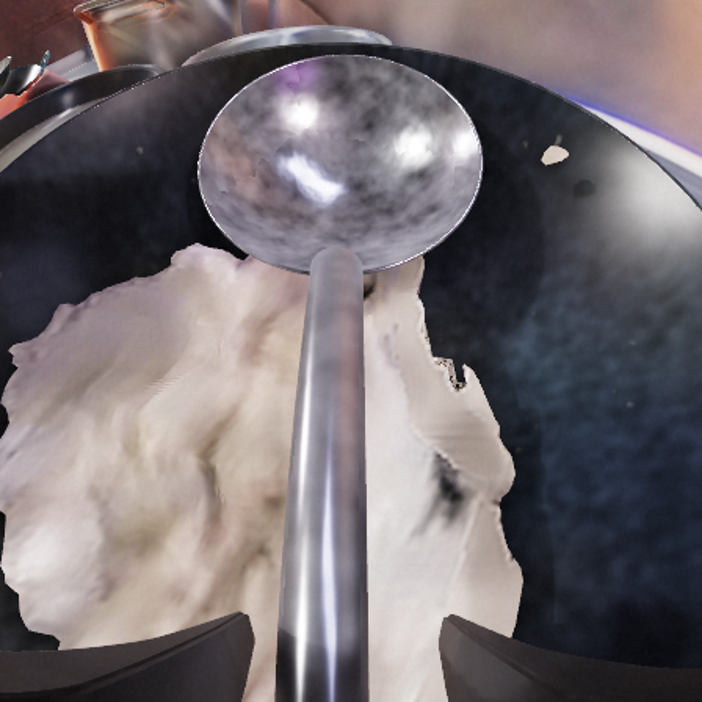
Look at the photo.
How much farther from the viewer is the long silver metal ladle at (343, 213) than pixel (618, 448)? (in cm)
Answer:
5.7
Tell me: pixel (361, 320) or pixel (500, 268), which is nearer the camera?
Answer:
pixel (361, 320)
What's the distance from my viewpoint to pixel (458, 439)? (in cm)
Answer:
15.9
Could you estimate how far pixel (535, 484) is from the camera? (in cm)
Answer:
15.9
